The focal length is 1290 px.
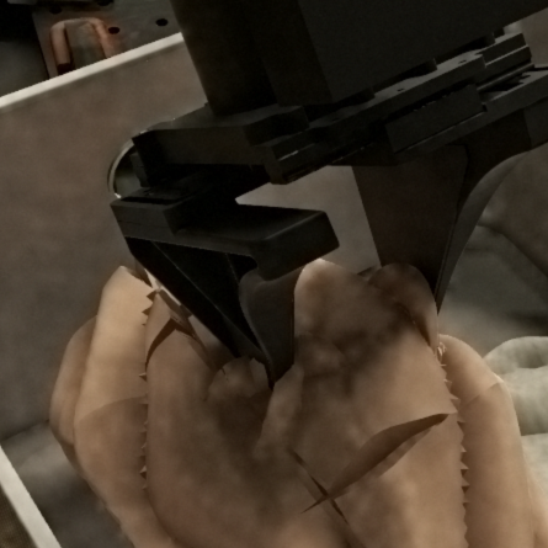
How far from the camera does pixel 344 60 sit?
25.8 centimetres

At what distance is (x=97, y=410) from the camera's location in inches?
16.56

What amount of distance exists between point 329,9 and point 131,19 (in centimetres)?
45.3

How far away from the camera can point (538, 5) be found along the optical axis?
0.908 feet

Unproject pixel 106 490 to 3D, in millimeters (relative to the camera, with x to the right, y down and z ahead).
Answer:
(-52, 68, 409)

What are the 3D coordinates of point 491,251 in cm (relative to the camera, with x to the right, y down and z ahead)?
(10.3, -1.1, 60.7)

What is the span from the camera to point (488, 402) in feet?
1.31

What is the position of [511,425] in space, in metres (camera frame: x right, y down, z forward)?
(0.075, 0.048, 0.402)

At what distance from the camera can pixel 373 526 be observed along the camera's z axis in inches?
14.83

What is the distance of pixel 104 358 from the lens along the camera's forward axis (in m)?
0.44

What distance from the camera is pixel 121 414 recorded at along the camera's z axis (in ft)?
1.38

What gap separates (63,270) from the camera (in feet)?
1.64

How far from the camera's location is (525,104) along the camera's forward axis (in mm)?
334
